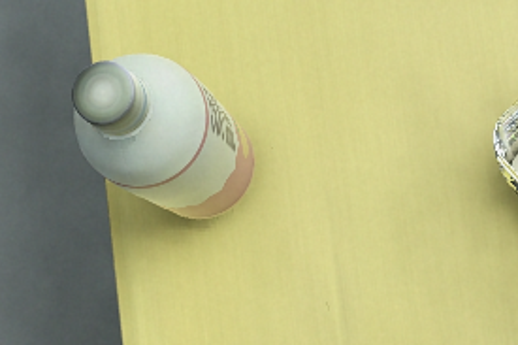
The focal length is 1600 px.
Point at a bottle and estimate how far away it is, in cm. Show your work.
Pixel: (213, 178)
Edges: (131, 192), (206, 87)
Apparent size = sqrt((206 - 131)^2 + (192 - 87)^2) = 129 px
Physical size ≈ 6.3 cm
Distance = focal length * physical size / apparent size = 1600 * 6.3 / 129 = 78.1 cm
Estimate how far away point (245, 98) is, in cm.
90.0
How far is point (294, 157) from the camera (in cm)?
89.3
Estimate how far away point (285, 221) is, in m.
0.890
